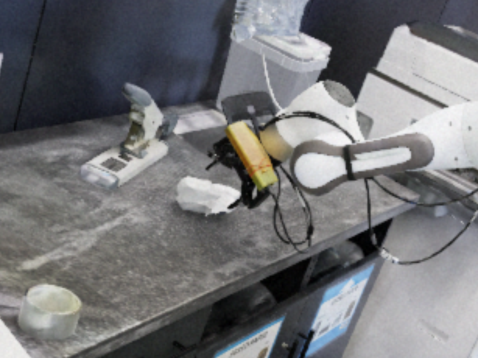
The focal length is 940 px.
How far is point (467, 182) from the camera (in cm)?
283.2
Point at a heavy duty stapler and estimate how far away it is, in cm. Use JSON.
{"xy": [137, 153], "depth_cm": 209.2}
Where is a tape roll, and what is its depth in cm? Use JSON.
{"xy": [41, 319], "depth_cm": 139.7}
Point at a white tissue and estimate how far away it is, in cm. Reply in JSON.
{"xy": [217, 200], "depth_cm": 196.7}
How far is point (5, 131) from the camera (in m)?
2.016
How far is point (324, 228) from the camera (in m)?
2.119
